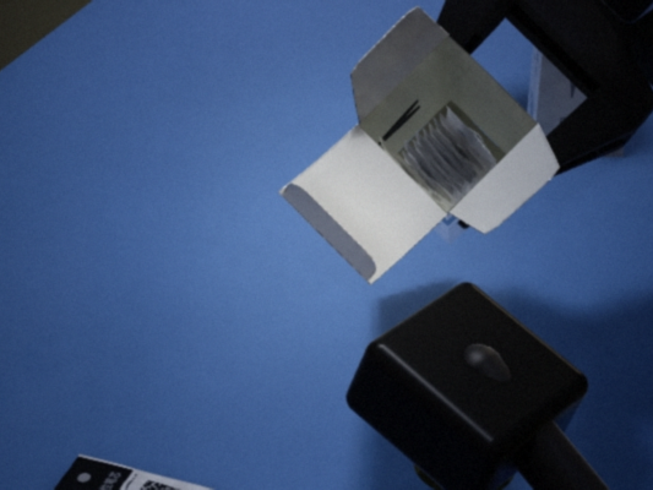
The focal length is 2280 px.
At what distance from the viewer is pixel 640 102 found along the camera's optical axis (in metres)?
0.84

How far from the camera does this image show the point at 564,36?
2.779 ft

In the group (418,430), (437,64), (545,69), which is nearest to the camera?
(418,430)

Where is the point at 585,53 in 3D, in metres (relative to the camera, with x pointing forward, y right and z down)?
(0.847, 0.096, -0.071)

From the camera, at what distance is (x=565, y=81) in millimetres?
1088

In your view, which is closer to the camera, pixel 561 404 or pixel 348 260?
pixel 561 404

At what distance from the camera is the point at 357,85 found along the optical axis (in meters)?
0.78

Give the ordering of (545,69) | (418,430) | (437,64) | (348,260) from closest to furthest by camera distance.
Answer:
1. (418,430)
2. (348,260)
3. (437,64)
4. (545,69)

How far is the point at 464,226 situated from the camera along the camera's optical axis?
0.87 m

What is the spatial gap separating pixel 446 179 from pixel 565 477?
0.29 m

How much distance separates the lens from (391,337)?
53.4 centimetres

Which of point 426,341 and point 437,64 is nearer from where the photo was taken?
point 426,341

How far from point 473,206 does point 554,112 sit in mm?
327

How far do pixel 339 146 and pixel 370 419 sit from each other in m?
0.26

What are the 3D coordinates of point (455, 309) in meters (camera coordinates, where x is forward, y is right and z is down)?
(0.547, 0.031, 0.015)

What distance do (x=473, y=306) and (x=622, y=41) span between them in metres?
0.32

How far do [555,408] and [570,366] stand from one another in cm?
1.4

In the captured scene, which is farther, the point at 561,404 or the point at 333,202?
the point at 333,202

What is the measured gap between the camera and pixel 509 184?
77.8 centimetres

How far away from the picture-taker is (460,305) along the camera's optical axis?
1.800 feet

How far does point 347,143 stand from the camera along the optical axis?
2.574 feet

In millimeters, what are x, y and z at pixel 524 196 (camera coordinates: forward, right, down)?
(771, 67, -16)

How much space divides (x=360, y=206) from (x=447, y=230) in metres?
0.11
